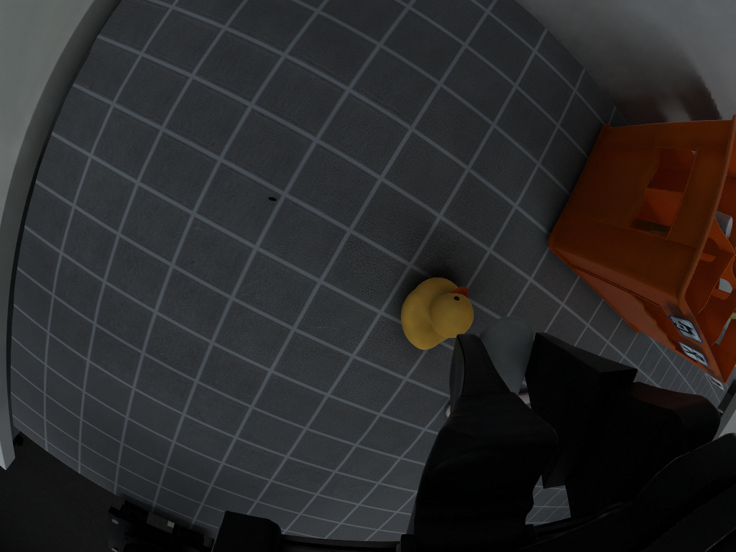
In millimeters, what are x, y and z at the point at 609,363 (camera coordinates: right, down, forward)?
(64, 23, 73)

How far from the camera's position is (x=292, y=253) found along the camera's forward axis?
214 mm

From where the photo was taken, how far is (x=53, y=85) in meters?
0.142

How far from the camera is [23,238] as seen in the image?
0.558 feet

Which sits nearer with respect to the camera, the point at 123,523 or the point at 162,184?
the point at 162,184

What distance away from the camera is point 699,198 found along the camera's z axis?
0.123m

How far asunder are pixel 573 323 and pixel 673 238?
152 mm

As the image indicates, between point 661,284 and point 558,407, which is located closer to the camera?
point 558,407

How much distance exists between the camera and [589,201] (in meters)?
0.211

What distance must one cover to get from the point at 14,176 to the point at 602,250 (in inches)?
16.78

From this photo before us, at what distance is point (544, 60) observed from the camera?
20.2 centimetres

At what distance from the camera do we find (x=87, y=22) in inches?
5.26

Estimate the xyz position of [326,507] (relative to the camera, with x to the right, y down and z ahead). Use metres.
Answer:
(-0.042, 0.234, 0.286)

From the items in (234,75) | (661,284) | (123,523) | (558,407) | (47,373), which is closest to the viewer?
(558,407)

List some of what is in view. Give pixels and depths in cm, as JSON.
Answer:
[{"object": "yellow rubber duck", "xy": [442, 315], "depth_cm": 19.9}, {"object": "orange cutlery holder", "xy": [661, 297], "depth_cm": 14.4}]

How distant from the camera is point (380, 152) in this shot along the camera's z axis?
205mm

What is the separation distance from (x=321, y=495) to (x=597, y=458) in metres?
0.288

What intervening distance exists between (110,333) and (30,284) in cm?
9.2
